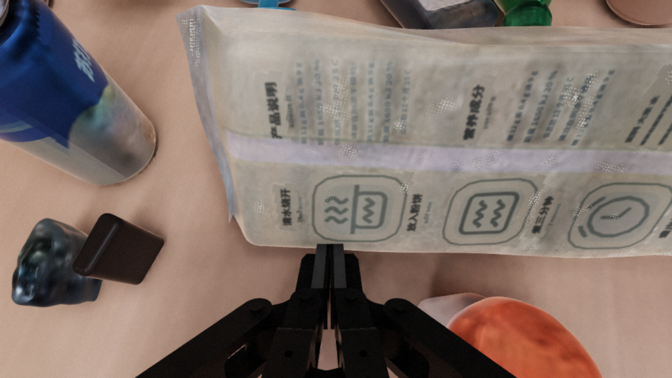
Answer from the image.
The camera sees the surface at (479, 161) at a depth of 13.8 centimetres.
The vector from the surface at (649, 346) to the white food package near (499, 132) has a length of 17.6 centimetres.
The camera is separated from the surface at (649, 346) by 19.3 centimetres.
